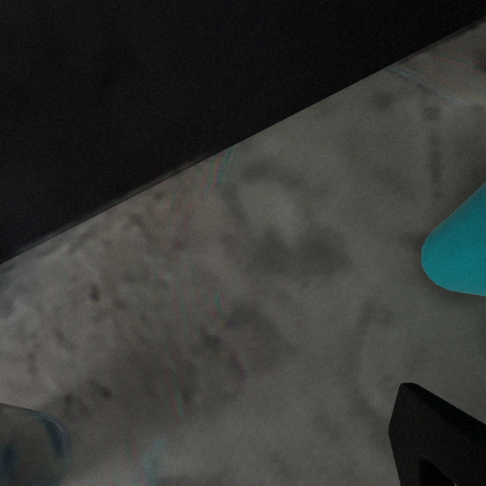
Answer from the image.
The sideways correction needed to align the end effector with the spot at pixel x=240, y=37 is 3.5cm to the right.
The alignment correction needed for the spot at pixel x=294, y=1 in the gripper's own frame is 7.0cm to the right and 6.4cm up.
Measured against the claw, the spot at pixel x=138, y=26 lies left.
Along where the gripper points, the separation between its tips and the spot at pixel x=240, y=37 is 31.2cm.
